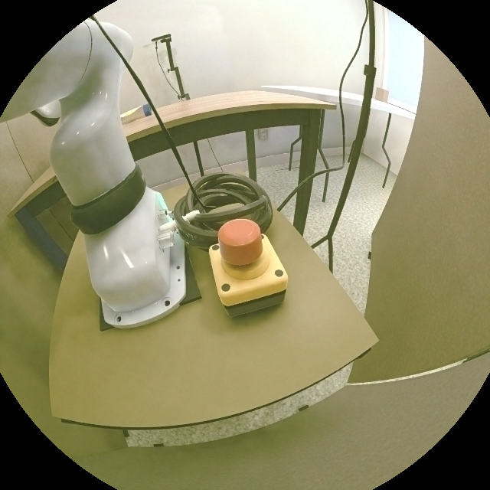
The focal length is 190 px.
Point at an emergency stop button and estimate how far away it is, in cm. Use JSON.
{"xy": [247, 240], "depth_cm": 16.5}
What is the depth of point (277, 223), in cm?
33.0
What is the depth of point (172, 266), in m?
0.265
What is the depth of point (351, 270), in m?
0.896
